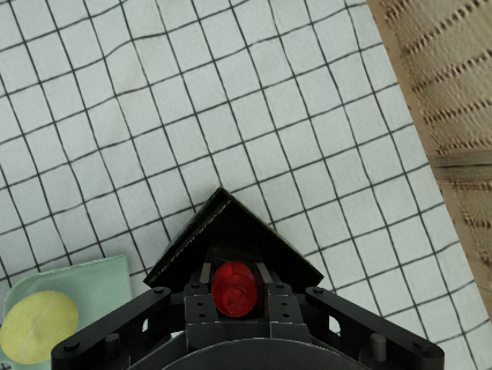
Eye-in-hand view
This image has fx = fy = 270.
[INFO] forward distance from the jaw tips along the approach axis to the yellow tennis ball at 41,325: 5.7 centimeters
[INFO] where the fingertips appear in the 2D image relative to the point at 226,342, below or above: above
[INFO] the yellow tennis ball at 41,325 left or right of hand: left
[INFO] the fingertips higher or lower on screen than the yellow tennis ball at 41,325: higher
